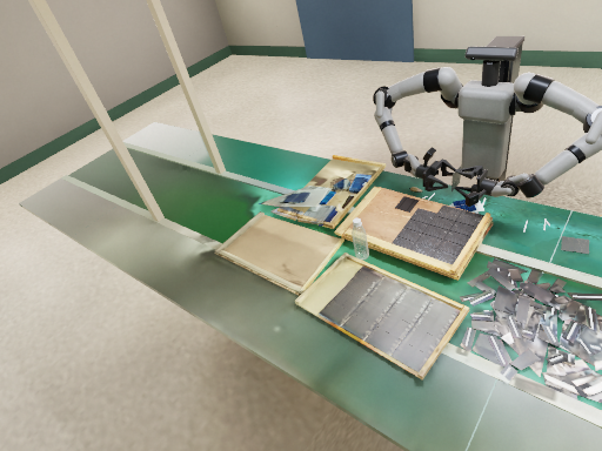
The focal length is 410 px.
Operator: Which of the empty wooden tray at [298, 267] and the plates at [362, 310] is the camera farther from?
Robot: My answer is the empty wooden tray.
Operator: How far back from the lens is the surface at [180, 239]?
Robot: Depth: 1.90 m.
Operator: Could you estimate how far the surface at [534, 180] is from the camera?
Robot: Somewhere near 1.32 m.
Operator: Let me know the depth of the plastic water bottle at [360, 246].
Robot: Maybe 1.51 m.
